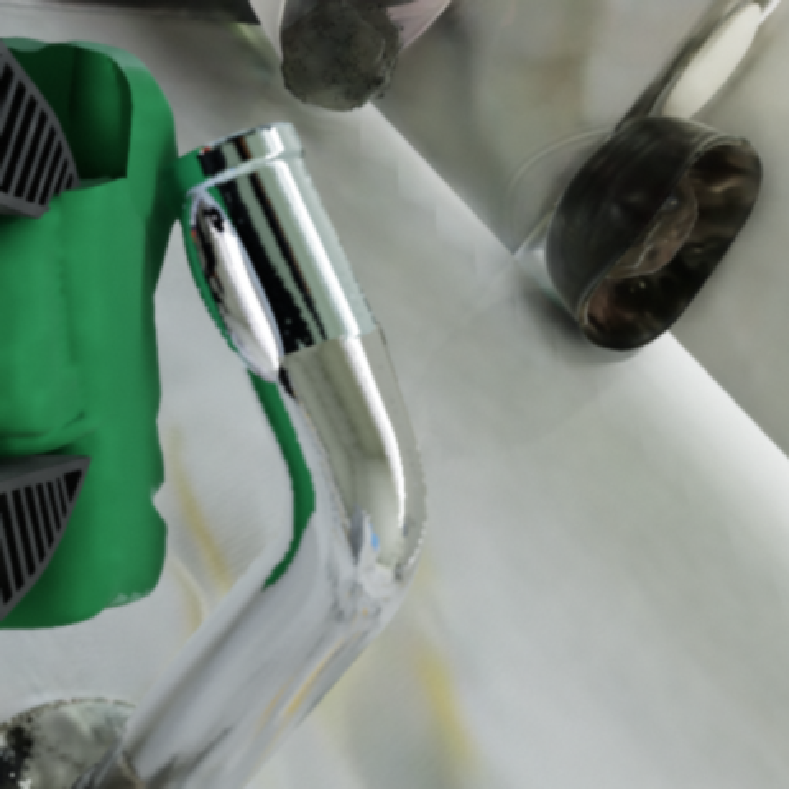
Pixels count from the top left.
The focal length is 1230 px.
<question>How far is the chrome wall faucet at (331, 462) displaced sideways from the gripper fingers?</question>
<answer>right: 4.2 cm</answer>
<question>How far away does the chrome wall faucet at (331, 462) sit from the point where this was shot?</question>
<answer>20.0 cm</answer>
<question>Compute the x-y correction (end-effector frame, no approach) needed to point the gripper at the dark bowl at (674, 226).</question>
<answer>right: 10.4 cm, up: 5.9 cm</answer>
<question>Could you estimate how far the grey scrubber is from the fingertips of the gripper?</question>
<answer>33.4 cm</answer>
